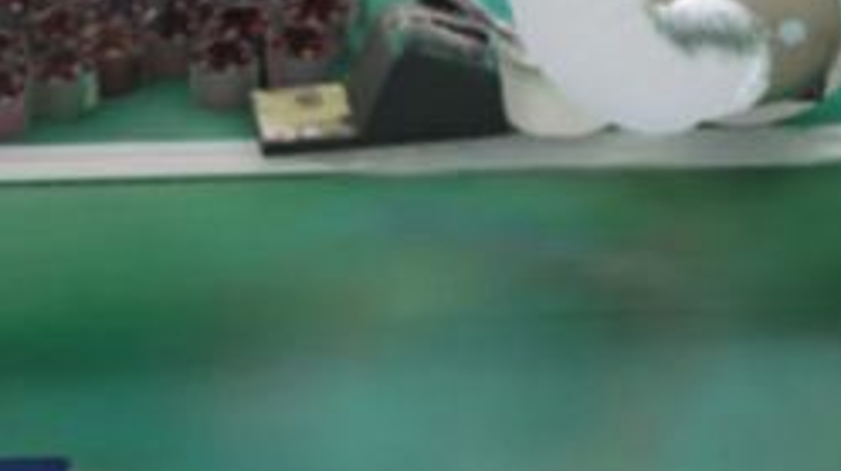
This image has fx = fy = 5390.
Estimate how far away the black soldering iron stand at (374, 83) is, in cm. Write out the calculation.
Actual size ≈ 8.4 cm
Endpoints: (370, 27), (380, 145)
Size in pixels = √((380 − 370)² + (145 − 27)²) = 118 px
Depth = focal length × actual size / size in pixels = 5390 × 8.4 / 118 = 383.7 cm
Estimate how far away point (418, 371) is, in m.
3.407
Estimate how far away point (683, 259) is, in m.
3.525
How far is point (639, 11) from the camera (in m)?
3.374
